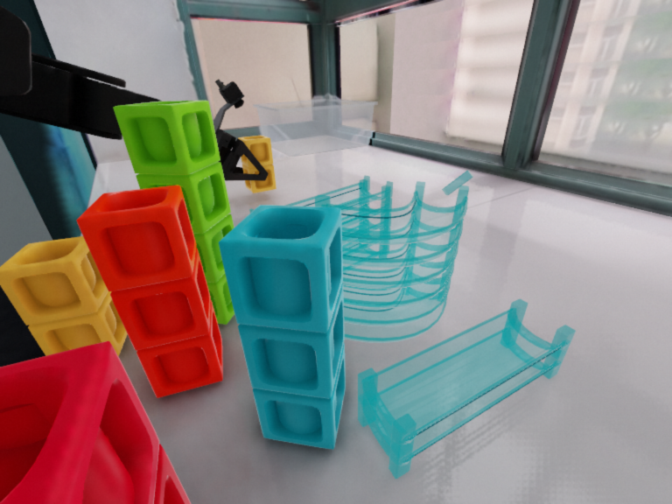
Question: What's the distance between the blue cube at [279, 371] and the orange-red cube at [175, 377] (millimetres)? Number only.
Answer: 102

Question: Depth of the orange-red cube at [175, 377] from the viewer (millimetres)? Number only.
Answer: 221

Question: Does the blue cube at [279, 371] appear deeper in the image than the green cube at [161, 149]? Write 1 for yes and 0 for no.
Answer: 0

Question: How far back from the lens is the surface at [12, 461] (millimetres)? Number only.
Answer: 76

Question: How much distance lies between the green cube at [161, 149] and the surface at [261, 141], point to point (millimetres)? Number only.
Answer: 335

